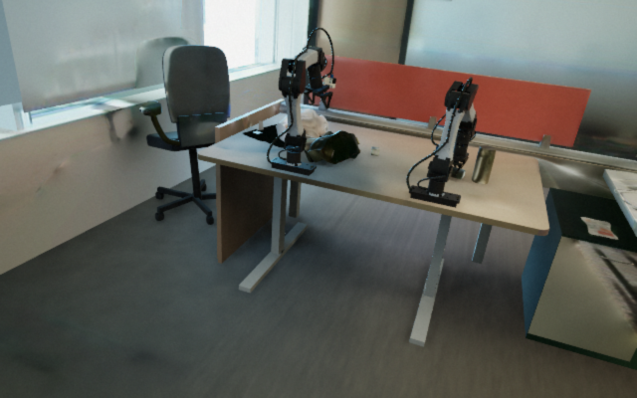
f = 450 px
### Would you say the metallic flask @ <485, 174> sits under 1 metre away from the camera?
no

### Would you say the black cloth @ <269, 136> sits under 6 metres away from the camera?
yes

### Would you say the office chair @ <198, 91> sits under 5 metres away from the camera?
yes

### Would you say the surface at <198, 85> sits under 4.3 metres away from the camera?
yes

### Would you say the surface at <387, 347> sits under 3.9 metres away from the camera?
yes

